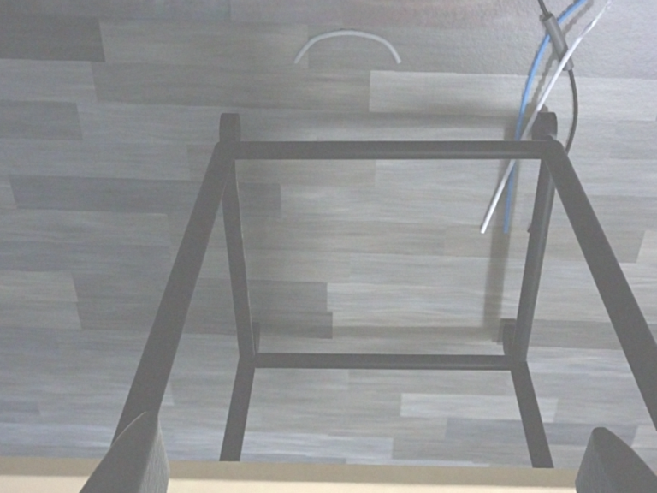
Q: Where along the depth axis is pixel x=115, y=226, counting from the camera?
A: 132 centimetres
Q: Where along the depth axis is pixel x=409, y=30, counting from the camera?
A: 111 centimetres
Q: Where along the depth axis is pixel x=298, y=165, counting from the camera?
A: 124 centimetres
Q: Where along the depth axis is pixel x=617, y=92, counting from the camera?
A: 115 centimetres
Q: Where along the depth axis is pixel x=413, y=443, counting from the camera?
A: 161 centimetres
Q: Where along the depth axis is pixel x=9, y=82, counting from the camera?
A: 118 centimetres
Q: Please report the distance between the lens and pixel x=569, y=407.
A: 153 centimetres
